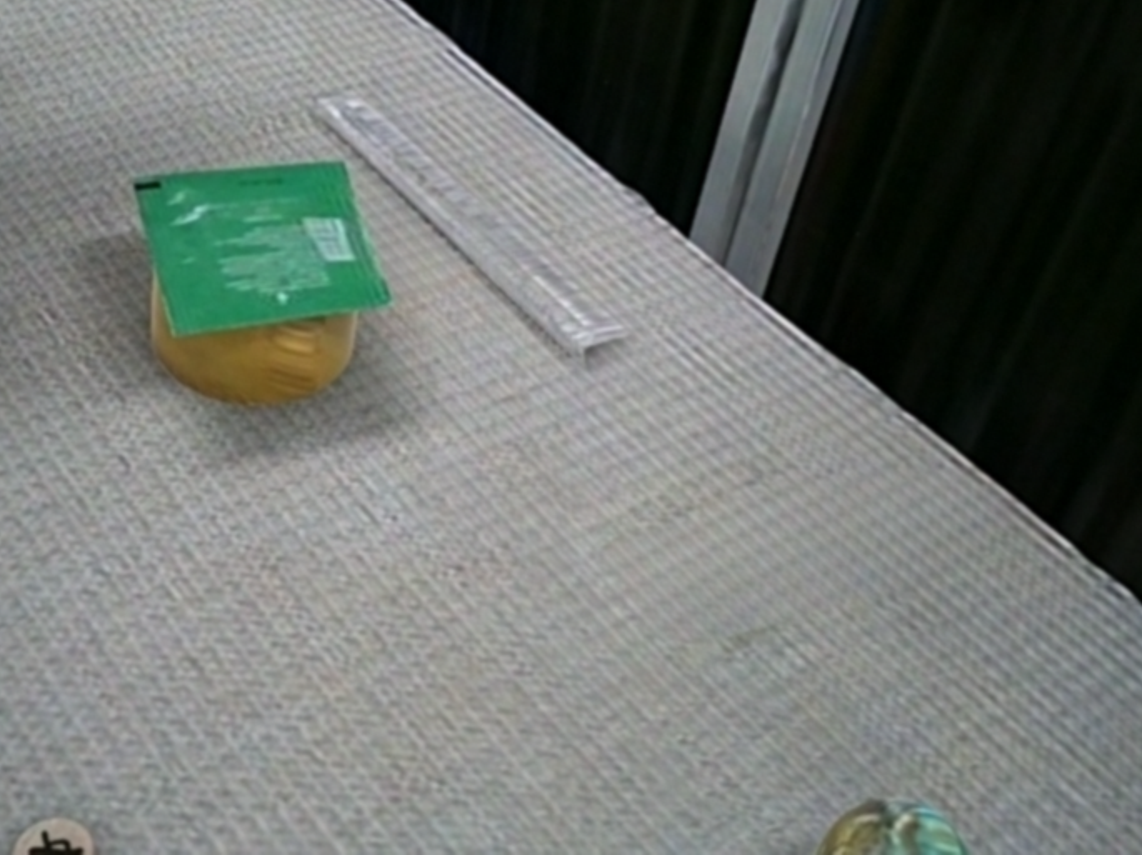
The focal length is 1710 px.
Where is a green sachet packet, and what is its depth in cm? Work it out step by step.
Location: (305, 215)
Edge pixels: (152, 257), (364, 226)
Size in pixels = √((364 - 152)² + (257 - 226)²) = 214 px
True size ≈ 9.2 cm
Distance = focal length × true size / size in pixels = 1710 × 9.2 / 214 = 73.5 cm
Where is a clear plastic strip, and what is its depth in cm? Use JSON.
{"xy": [499, 262], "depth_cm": 81.8}
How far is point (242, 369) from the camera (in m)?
0.71
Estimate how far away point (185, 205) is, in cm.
73.0
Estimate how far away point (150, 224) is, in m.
0.72
